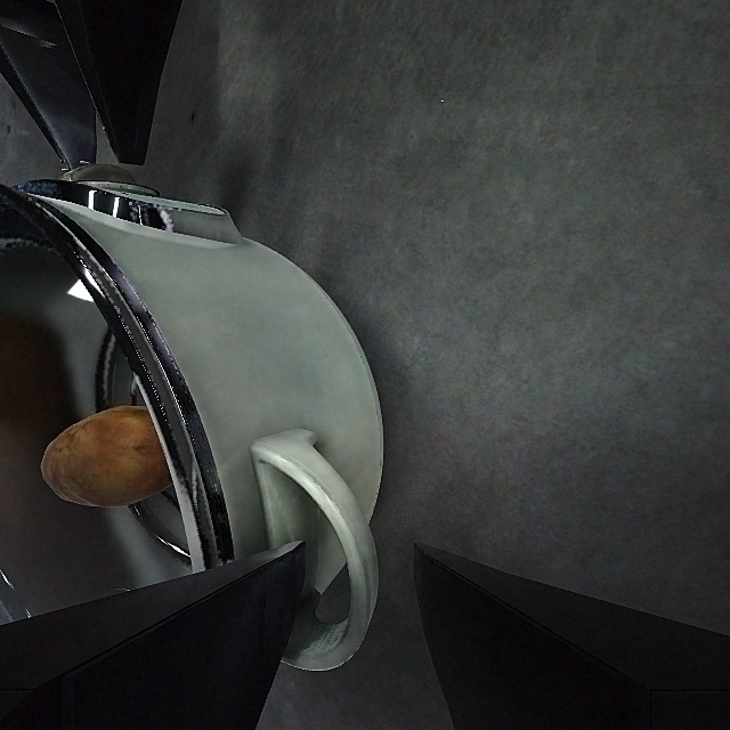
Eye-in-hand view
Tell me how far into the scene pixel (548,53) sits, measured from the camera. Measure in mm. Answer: Roughly 154 mm.
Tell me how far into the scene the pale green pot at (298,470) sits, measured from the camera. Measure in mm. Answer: Roughly 91 mm.
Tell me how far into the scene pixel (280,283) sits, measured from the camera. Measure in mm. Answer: Roughly 152 mm.
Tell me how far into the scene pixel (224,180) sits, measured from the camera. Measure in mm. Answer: Roughly 240 mm.
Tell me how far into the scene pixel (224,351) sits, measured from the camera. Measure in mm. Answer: Roughly 105 mm.
